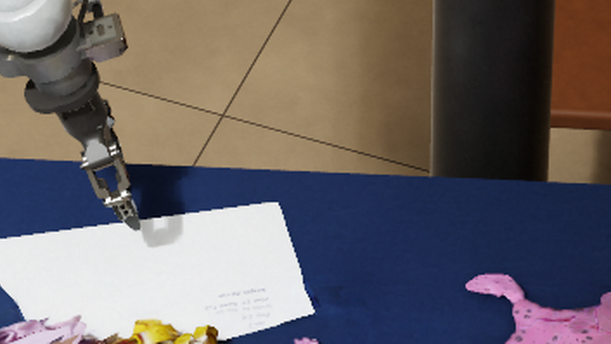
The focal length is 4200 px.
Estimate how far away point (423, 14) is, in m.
5.806
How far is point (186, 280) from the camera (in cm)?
438.6
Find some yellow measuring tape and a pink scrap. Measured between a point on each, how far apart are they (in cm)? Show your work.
Yellow measuring tape: pixel (144, 324), depth ≈ 428.6 cm
Pink scrap: pixel (501, 287), depth ≈ 435.8 cm
Offset across the image ≈ 37.2 cm
Depth offset = 435.8 − 428.6 = 7.2 cm
Total distance = √(offset across the image² + depth offset²) = √(37.2² + 7.2²) = 37.9 cm
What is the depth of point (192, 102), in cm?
569.0
